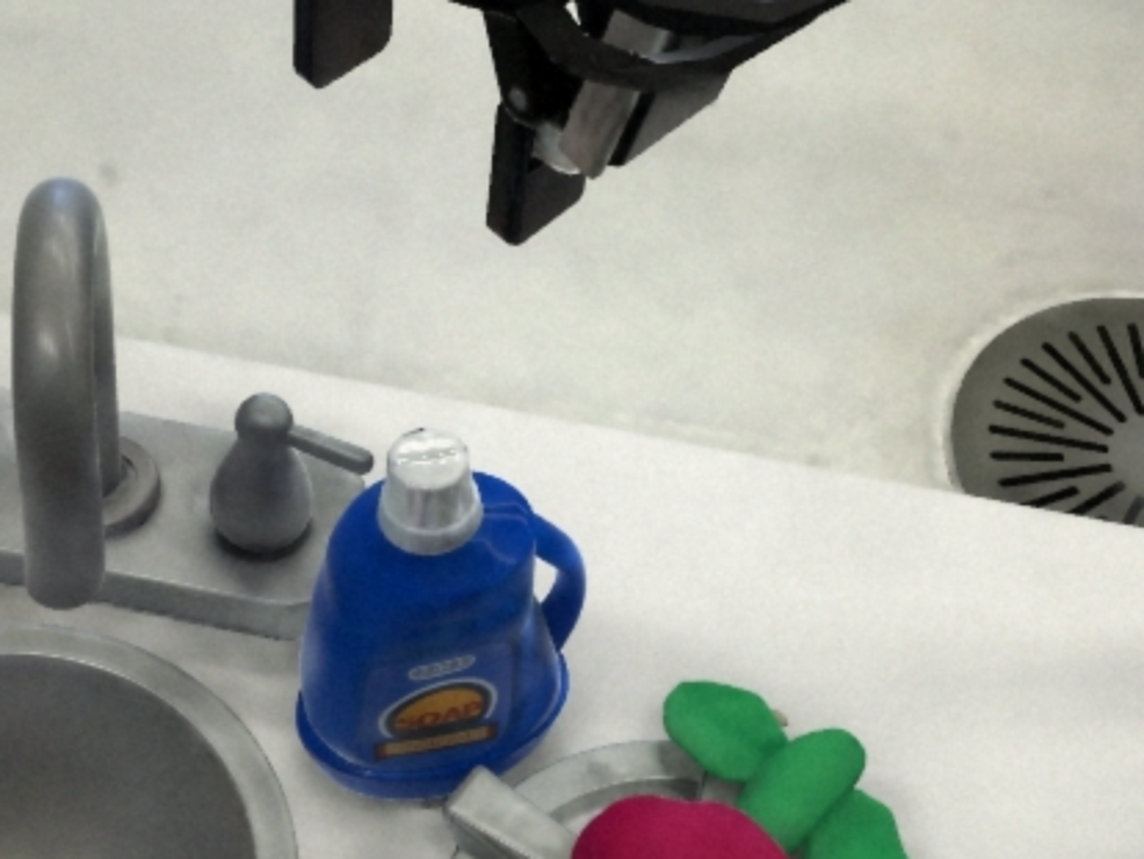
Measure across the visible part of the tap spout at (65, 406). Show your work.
Physical size ≈ 10.4 cm
Endpoints: (53, 177), (76, 607)
Apparent size = √((76 - 53)² + (607 - 177)²) = 431 px
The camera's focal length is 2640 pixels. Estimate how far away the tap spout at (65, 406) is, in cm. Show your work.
Depth = focal length × physical size / apparent size = 2640 × 10.4 / 431 = 63.7 cm
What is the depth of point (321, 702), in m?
0.679
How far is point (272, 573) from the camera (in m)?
0.738
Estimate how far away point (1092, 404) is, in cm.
140.7
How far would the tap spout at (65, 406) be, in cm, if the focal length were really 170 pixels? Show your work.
Depth = focal length × physical size / apparent size = 170 × 10.4 / 431 = 4.1 cm
